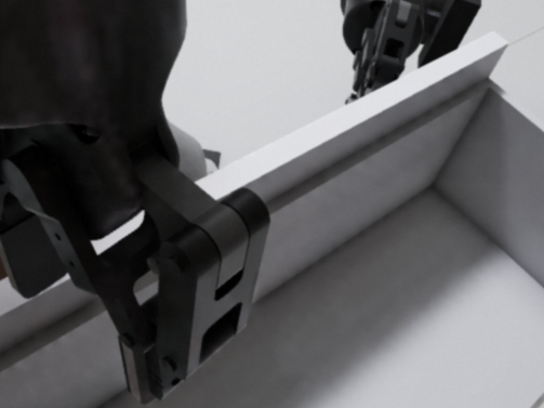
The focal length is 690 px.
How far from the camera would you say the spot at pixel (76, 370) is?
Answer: 400 millimeters
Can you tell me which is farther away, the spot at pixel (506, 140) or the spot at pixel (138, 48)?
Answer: The spot at pixel (506, 140)
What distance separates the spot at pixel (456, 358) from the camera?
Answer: 547 millimeters
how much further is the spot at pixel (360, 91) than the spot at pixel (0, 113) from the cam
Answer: 456 millimeters
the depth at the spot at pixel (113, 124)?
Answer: 153 millimeters
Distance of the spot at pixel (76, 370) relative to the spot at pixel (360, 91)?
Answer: 334 millimeters
